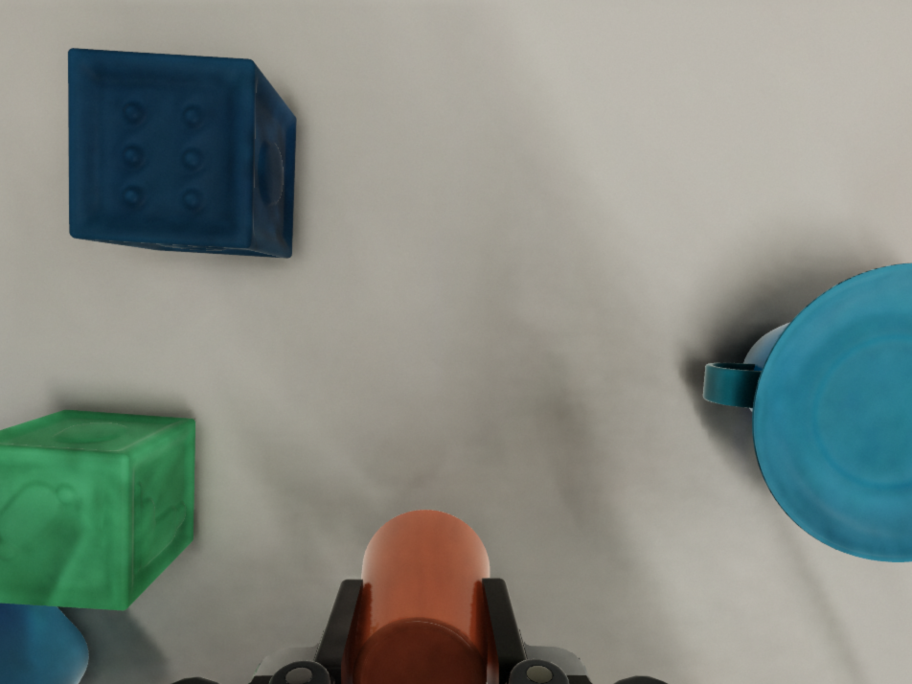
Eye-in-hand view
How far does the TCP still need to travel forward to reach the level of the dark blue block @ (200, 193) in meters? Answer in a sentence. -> The approach-axis offset between the TCP and the dark blue block @ (200, 193) is 0.026 metres.
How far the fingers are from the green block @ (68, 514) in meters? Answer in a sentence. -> The distance from the fingertips to the green block @ (68, 514) is 0.120 metres.
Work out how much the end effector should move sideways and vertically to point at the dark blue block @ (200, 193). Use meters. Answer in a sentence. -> To aim the arm at the dark blue block @ (200, 193), jog it 0.068 metres left and 0.119 metres up.
